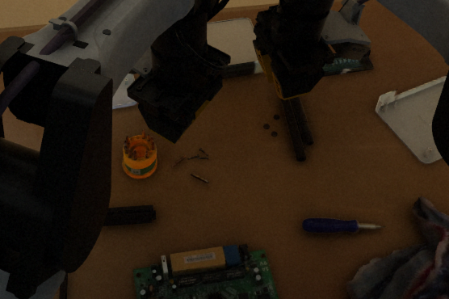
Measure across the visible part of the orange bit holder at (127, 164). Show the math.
Physical size ~ 5.4 cm
Edges: (139, 134), (139, 178)
Apparent size = 178 - 134 = 44 px
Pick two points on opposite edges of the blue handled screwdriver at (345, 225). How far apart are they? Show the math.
Physical size ~ 9.2 cm
Edges: (302, 225), (381, 225)
Apparent size = 381 - 302 = 79 px
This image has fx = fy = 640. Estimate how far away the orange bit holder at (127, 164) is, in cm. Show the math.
Depth = focal length * physical size / apparent size = 640 * 5.4 / 44 = 78.5 cm
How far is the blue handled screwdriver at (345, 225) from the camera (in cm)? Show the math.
Depth = focal length * physical size / apparent size = 640 * 9.2 / 79 = 74.5 cm
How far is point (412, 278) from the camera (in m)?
0.674
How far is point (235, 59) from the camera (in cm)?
93.6
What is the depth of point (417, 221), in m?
0.734
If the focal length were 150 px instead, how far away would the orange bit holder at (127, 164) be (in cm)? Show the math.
Depth = focal length * physical size / apparent size = 150 * 5.4 / 44 = 18.4 cm
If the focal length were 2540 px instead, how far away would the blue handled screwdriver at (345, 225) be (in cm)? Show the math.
Depth = focal length * physical size / apparent size = 2540 * 9.2 / 79 = 295.8 cm
